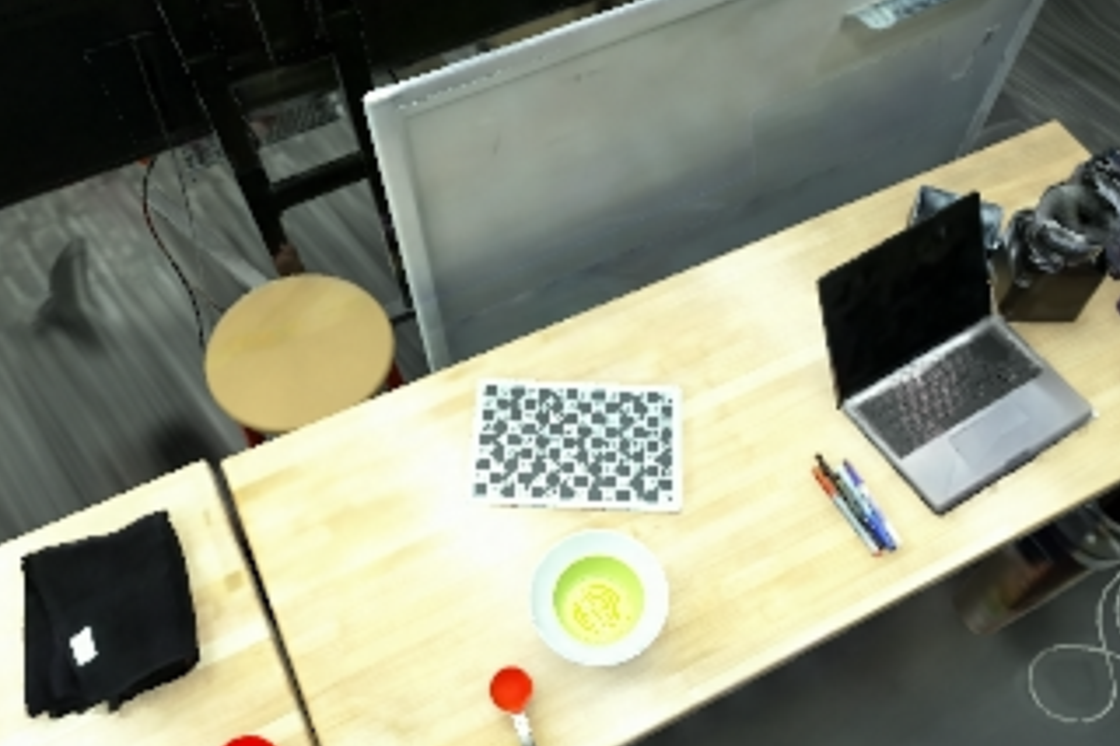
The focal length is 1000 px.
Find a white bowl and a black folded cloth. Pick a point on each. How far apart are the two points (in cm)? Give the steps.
White bowl: pixel (561, 551), depth ≈ 129.5 cm
Black folded cloth: pixel (141, 632), depth ≈ 123.9 cm
Difference across the image ≈ 52.4 cm
Depth difference = 129.5 - 123.9 = 5.6 cm
Straight-line distance = √(difference across the image² + depth difference²) = √(52.4² + 5.6²) = 52.7 cm
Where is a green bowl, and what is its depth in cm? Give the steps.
Pixel: (593, 597)
Opposite edges: (567, 567), (633, 633)
Size in the image = √((633 - 567)² + (633 - 567)²) = 93 px
Real size ≈ 11.9 cm
Distance = focal length · real size / size in the image = 1000 · 11.9 / 93 = 128.0 cm
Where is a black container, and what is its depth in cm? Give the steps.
Pixel: (1044, 264)
Opposite edges: (1053, 190), (1053, 322)
Size in the image = 322 - 190 = 132 px
Real size ≈ 20.8 cm
Distance = focal length · real size / size in the image = 1000 · 20.8 / 132 = 157.6 cm
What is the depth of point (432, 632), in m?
1.300
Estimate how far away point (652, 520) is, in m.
1.387
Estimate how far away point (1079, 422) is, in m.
1.469
